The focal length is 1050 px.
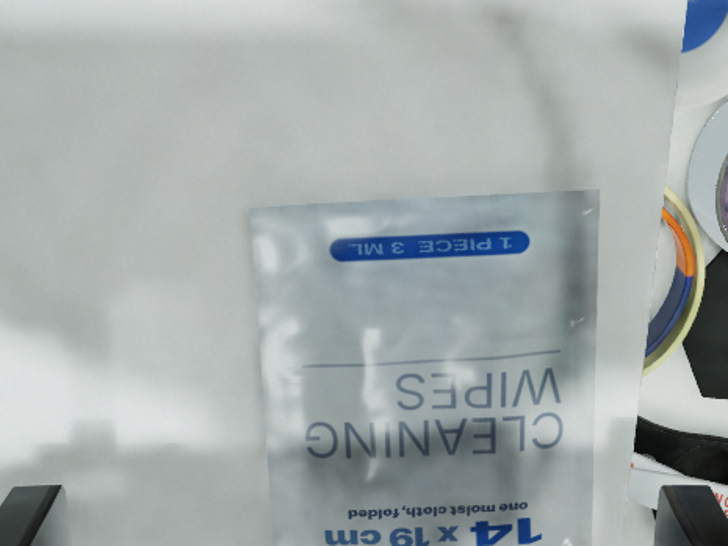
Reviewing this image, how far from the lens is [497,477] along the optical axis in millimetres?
183

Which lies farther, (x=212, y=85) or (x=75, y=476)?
(x=75, y=476)

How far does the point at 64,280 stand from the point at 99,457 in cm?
3.3

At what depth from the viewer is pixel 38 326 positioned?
0.175 m

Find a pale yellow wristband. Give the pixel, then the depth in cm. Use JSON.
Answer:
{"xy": [681, 213], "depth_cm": 30.8}

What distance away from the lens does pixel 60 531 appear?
0.146m

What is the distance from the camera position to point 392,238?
16.9 centimetres

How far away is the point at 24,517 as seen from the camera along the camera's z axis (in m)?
0.140

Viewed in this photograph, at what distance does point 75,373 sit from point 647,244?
0.321 ft

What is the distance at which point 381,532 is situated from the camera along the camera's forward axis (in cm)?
18.7

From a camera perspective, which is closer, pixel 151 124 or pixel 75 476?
pixel 151 124

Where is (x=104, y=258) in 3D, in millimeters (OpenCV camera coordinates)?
(-42, -2, 171)

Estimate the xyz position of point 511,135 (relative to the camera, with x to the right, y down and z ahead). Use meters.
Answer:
(0.023, -0.022, 0.164)

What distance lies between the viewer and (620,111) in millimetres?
163

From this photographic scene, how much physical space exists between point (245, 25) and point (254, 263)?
0.122 ft

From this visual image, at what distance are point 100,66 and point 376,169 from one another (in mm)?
45

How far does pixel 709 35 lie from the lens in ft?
0.920

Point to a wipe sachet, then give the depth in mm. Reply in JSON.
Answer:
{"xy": [387, 468], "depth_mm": 182}
